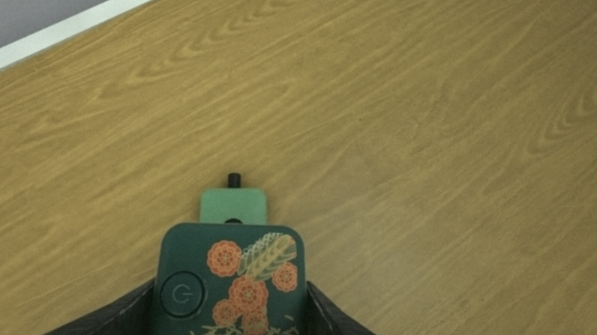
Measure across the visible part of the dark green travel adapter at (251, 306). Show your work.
Physical span: about 5.5 cm
Opposite edges: (152, 305), (306, 307)
Span in the image = sqrt((306 - 152)^2 + (307 - 305)^2) = 154 px
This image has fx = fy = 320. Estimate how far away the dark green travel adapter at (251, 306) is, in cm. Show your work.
Distance = focal length * physical span / span in the image = 320 * 5.5 / 154 = 11.4 cm
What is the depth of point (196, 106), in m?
0.271
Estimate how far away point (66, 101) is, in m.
0.267
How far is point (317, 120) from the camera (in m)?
0.272
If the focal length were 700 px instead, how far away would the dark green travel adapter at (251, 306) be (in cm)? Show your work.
Distance = focal length * physical span / span in the image = 700 * 5.5 / 154 = 25.0 cm
